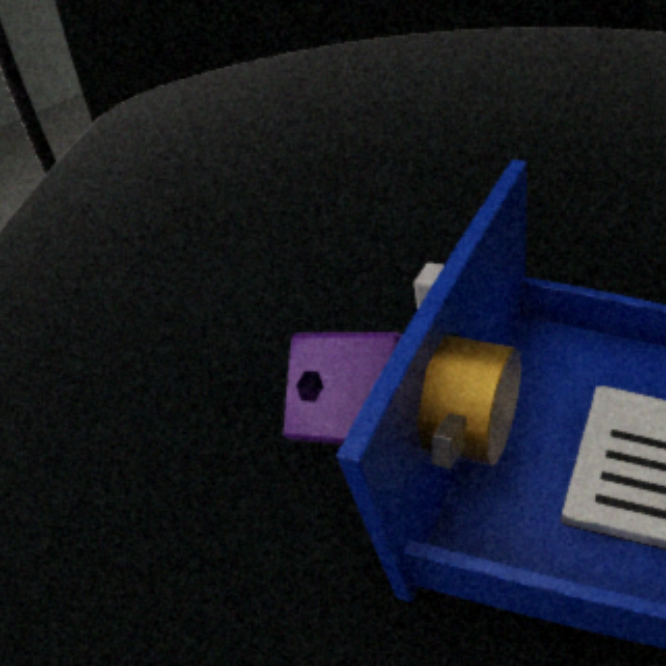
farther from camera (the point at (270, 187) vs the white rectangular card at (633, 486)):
the point at (270, 187)
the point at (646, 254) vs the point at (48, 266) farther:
the point at (48, 266)
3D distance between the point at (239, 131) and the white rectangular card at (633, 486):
12.6 inches
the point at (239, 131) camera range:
14.3 inches
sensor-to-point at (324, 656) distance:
4.7 inches
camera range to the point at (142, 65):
29.8 inches
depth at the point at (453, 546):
4.5 inches
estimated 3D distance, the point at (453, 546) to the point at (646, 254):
5.6 inches
